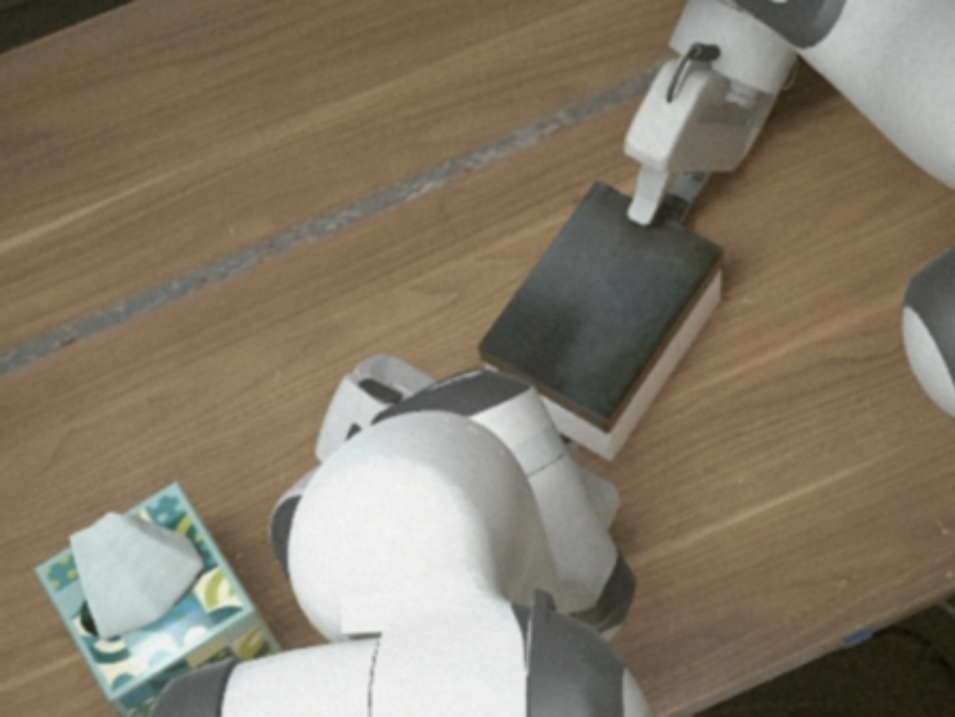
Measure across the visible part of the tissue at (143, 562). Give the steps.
Physical size ~ 8.2 cm
Endpoints: (83, 586), (193, 544)
Size in the image = sqrt((193 - 83)**2 + (586 - 544)**2) = 118 px
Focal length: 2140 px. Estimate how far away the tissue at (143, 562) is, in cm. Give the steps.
Depth = focal length * physical size / size in the image = 2140 * 8.2 / 118 = 148.7 cm
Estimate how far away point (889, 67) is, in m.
1.211
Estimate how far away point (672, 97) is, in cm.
147.7
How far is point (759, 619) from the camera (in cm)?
153.3
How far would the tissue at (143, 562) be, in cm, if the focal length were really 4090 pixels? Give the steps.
Depth = focal length * physical size / size in the image = 4090 * 8.2 / 118 = 284.2 cm
